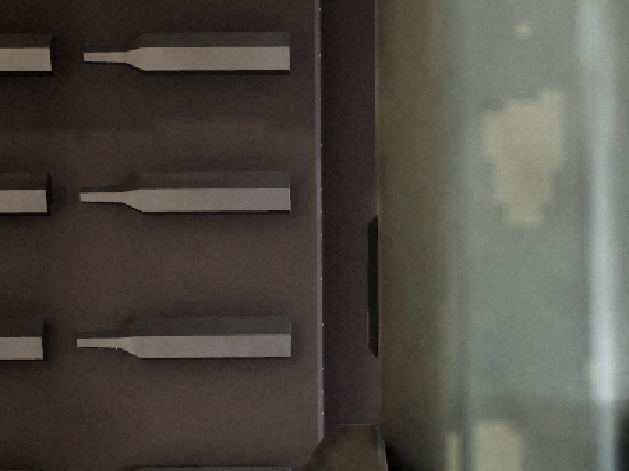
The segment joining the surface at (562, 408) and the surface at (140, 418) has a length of 2.3 in.
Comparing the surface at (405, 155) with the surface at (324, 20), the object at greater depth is the surface at (324, 20).
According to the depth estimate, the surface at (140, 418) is 4.8 in from the camera.
